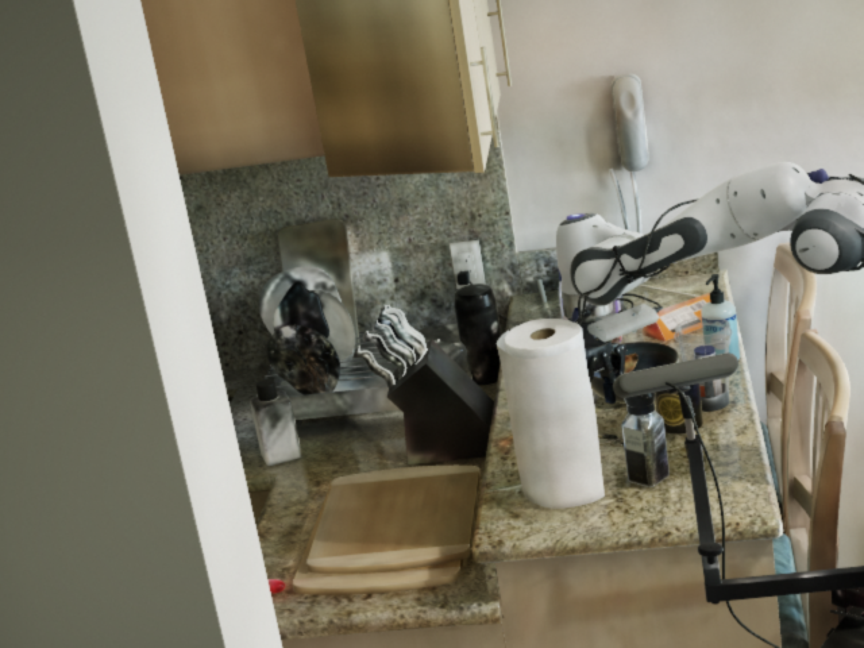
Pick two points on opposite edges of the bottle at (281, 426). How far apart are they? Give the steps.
Actual span ≈ 8.4 cm
Edges: (256, 432), (295, 423)
Span in pixels = √((295 − 256)² + (432 − 423)²) = 40 px
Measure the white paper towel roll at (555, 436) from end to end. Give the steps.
Actual span ≈ 32.2 cm
Edges: (536, 320), (567, 507)
Span in pixels = √((567 − 536)² + (507 − 320)²) = 190 px
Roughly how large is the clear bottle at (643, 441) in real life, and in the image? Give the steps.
Actual span ≈ 12.7 cm
Edges: (641, 416), (649, 487)
Span in pixels = √((649 − 641)² + (487 − 416)²) = 71 px
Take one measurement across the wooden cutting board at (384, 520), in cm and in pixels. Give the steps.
Actual span ≈ 29.5 cm
Edges: (318, 524), (475, 515)
Span in pixels = √((475 − 318)² + (524 − 515)²) = 157 px
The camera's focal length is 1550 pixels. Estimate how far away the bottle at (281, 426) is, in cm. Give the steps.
Depth = focal length × actual span / span in pixels = 1550 × 8.4 / 40 = 325.5 cm
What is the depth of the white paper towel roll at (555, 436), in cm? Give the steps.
Depth = focal length × actual span / span in pixels = 1550 × 32.2 / 190 = 262.7 cm
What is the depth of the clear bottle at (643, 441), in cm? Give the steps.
Depth = focal length × actual span / span in pixels = 1550 × 12.7 / 71 = 277.3 cm
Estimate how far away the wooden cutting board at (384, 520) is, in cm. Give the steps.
Depth = focal length × actual span / span in pixels = 1550 × 29.5 / 157 = 291.2 cm
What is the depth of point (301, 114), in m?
3.224
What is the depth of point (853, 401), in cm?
366.4
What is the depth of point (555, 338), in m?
2.577
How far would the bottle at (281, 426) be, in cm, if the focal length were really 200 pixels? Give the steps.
Depth = focal length × actual span / span in pixels = 200 × 8.4 / 40 = 42.0 cm
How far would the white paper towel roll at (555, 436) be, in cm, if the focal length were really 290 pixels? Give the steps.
Depth = focal length × actual span / span in pixels = 290 × 32.2 / 190 = 49.1 cm
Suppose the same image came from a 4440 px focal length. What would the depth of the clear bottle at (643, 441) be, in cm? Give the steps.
Depth = focal length × actual span / span in pixels = 4440 × 12.7 / 71 = 794.2 cm
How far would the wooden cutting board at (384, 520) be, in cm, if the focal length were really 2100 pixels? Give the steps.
Depth = focal length × actual span / span in pixels = 2100 × 29.5 / 157 = 394.6 cm
